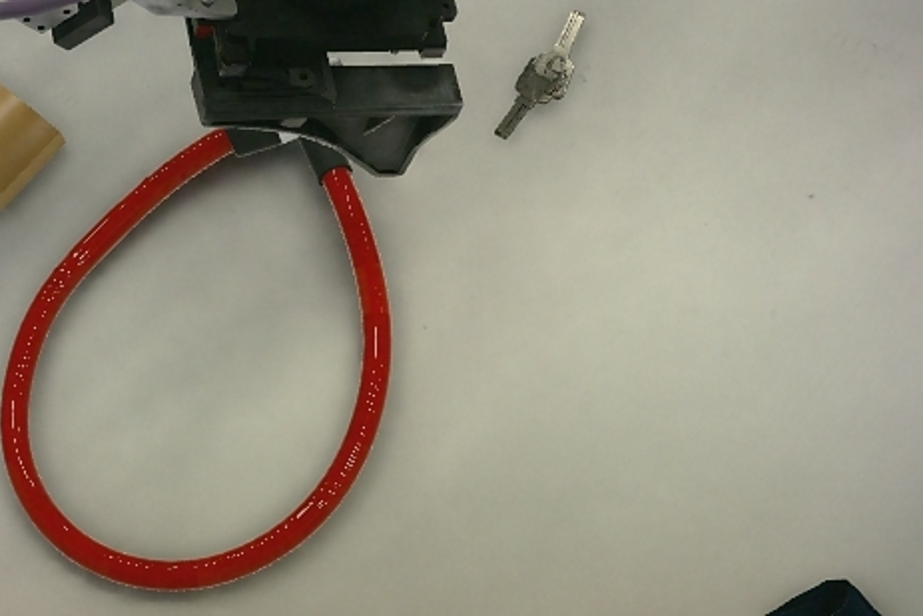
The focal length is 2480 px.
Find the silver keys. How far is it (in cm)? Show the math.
Location: (555, 68)
Edges: (524, 66), (567, 88)
Apparent span = √((567 − 524)² + (88 − 66)²) = 48 px
Actual span ≈ 2.2 cm
Depth = focal length × actual span ÷ apparent span = 2480 × 2.2 ÷ 48 = 113.7 cm
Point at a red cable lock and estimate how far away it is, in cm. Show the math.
Location: (44, 513)
Edges: (45, 538), (366, 216)
Apparent span = √((366 − 45)² + (538 − 216)²) = 455 px
Actual span ≈ 19.6 cm
Depth = focal length × actual span ÷ apparent span = 2480 × 19.6 ÷ 455 = 106.8 cm
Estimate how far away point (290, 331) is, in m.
1.090
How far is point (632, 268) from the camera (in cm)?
107.9
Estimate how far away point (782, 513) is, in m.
1.025
